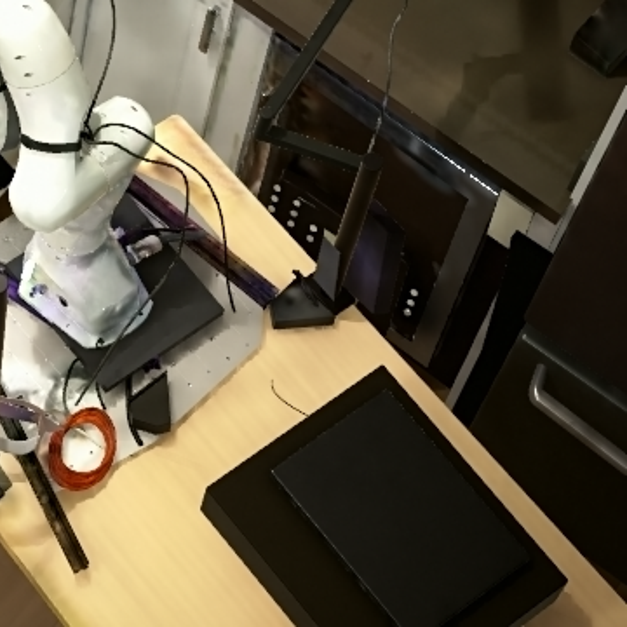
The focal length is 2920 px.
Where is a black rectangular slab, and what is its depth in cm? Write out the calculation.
Pixel: (380, 518)
Edge pixels: (328, 430), (471, 602)
Size in pixels = sqrt((471 - 328)**2 + (602 - 430)**2) = 224 px
Physical size ~ 34.0 cm
Depth = focal length * physical size / size in pixels = 2920 * 34.0 / 224 = 443.2 cm
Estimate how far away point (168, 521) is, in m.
4.50
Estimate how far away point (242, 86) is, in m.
5.16
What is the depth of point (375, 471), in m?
4.45
